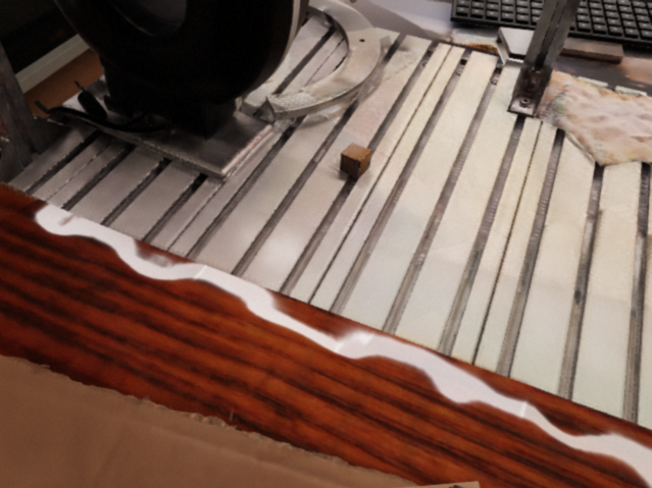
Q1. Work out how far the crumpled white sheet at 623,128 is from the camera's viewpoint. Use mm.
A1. About 525 mm.

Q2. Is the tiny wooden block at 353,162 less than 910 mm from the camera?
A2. yes

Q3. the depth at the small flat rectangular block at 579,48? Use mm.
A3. 638 mm.

